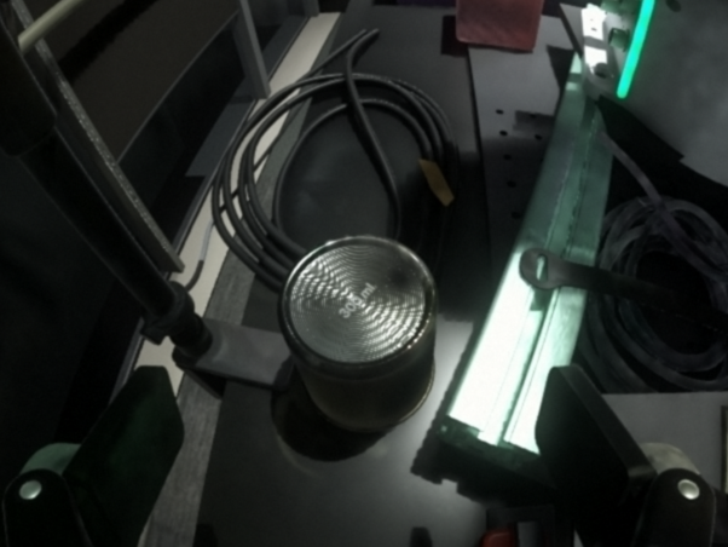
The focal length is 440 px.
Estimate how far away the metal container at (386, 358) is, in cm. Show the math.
Real size ≈ 5.4 cm
Edges: (281, 332), (436, 332)
Size in the image = 436 − 281 = 155 px
Depth = focal length × real size ÷ size in the image = 440 × 5.4 ÷ 155 = 15.3 cm
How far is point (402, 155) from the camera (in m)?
0.284
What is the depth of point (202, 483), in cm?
105.5
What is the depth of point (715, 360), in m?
0.175
